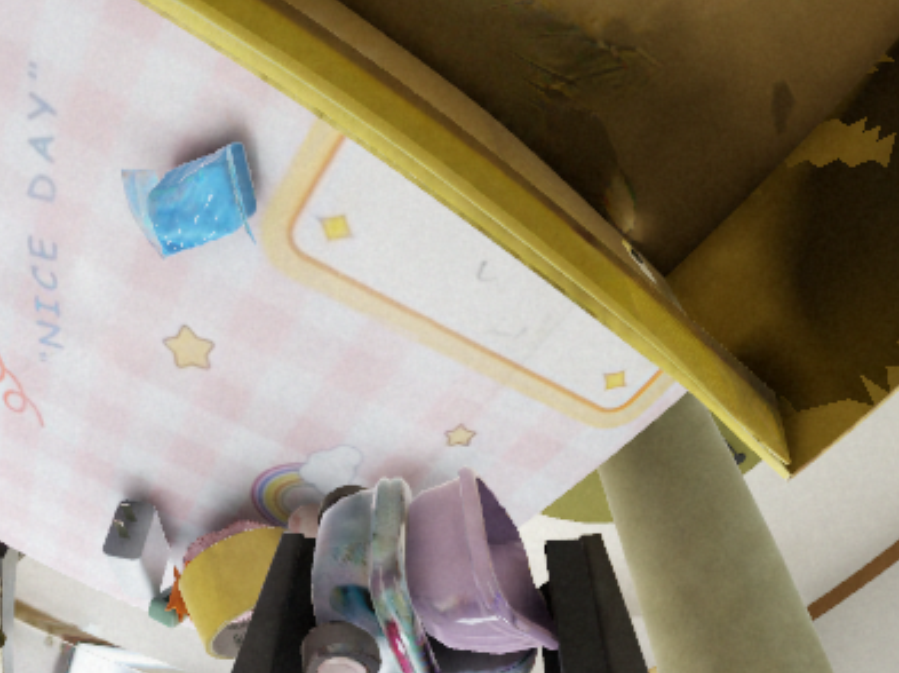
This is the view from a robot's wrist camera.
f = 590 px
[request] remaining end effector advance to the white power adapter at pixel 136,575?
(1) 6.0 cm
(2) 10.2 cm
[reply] 2
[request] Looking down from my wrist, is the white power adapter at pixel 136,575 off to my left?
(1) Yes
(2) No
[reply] 1
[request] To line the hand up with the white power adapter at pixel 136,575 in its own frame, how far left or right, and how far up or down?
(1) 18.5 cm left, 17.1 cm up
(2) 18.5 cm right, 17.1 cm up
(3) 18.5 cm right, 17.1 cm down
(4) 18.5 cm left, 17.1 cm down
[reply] 4
